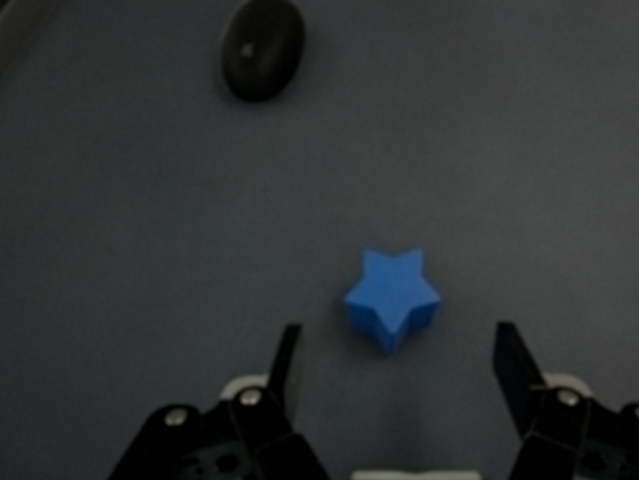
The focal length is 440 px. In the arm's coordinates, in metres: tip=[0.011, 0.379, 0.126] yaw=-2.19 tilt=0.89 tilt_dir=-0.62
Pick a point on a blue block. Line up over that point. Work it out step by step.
Blue block: at (383, 313)
Going straight down, the gripper lands at: (393, 363)
Offset right in the image ≈ -0.005 m
Offset up in the image ≈ 0.012 m
Image right, in the arm's axes = (cos(yaw), sin(yaw)) = (cos(-2.19), sin(-2.19)) = (-0.580, -0.814)
Image up, in the arm's axes = (-sin(yaw), cos(yaw)) = (0.814, -0.580)
Move = offset right × image right + offset up × image up = -0.005 × (-0.580, -0.814) + 0.012 × (0.814, -0.580) = (0.013, -0.003) m
New position = tip + move = (0.011, 0.379) + (0.013, -0.003) = (0.024, 0.376) m
Length of the move = √(0.013² + (-0.003)²) = 0.013 m
Already lined up (within 0.02 m)? 0.013 < 0.02, so yes
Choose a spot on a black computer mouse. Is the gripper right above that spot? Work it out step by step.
Black computer mouse: at (263, 59)
Going straight down, the gripper lands at: (393, 363)
Offset right in the image ≈ -0.083 m
Offset up in the image ≈ 0.195 m
Image right, in the arm's axes = (cos(yaw), sin(yaw)) = (cos(-2.19), sin(-2.19)) = (-0.580, -0.814)
Image up, in the arm's axes = (-sin(yaw), cos(yaw)) = (0.814, -0.580)
Move = offset right × image right + offset up × image up = -0.083 × (-0.580, -0.814) + 0.195 × (0.814, -0.580) = (0.207, -0.046) m
New position = tip + move = (0.011, 0.379) + (0.207, -0.046) = (0.218, 0.333) m
Length of the move = √(0.207² + (-0.046)²) = 0.212 m
Lined up (within 0.02 m)? 0.212 ≥ 0.02, so no
